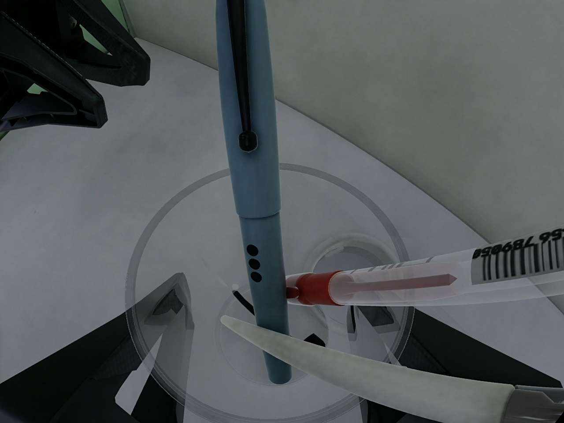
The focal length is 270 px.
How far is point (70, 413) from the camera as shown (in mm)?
28

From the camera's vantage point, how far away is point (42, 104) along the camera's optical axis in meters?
0.07

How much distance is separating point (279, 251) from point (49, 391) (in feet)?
0.23

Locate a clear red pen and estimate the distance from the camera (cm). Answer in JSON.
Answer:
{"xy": [505, 277], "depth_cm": 2.8}

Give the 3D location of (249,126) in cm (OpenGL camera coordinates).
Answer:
(-0.8, 2.0, -6.2)

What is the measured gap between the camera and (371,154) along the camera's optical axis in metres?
0.22

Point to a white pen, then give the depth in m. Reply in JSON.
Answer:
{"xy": [383, 388], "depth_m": 0.034}

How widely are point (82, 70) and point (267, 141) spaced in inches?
4.01

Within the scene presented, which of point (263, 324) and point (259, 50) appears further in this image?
point (263, 324)

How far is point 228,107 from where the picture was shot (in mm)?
64

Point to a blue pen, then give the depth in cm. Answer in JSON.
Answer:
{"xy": [271, 302], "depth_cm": 8.4}

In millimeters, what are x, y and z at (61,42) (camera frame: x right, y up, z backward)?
(-103, 79, -81)

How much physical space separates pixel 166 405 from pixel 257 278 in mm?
54

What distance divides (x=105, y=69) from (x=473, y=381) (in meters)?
0.14

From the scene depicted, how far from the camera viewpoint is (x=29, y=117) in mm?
77

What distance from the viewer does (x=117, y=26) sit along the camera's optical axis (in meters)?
0.07

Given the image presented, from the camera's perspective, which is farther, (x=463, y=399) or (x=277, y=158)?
(x=277, y=158)

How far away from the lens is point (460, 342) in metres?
0.05

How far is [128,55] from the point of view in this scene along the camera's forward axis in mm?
78

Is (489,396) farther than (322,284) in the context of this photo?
No
